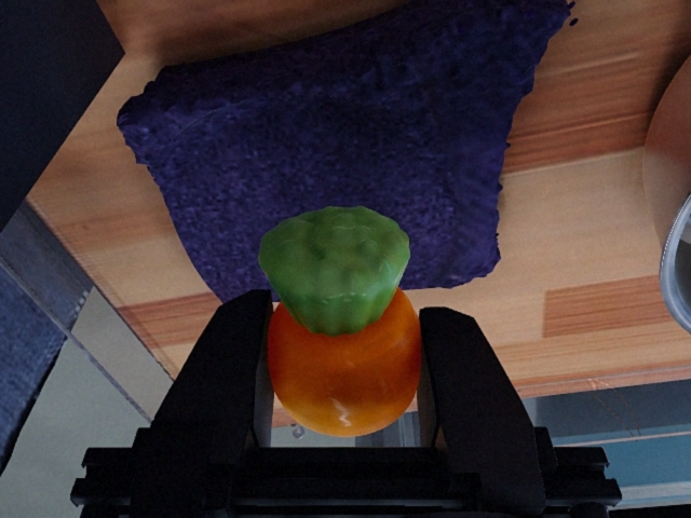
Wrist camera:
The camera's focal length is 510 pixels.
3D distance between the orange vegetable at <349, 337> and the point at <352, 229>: 22 mm
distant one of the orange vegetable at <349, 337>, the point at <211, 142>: the point at <211, 142>
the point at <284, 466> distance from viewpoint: 99 mm
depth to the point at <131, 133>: 125 mm
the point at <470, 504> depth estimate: 91 mm
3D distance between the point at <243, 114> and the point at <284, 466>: 85 mm
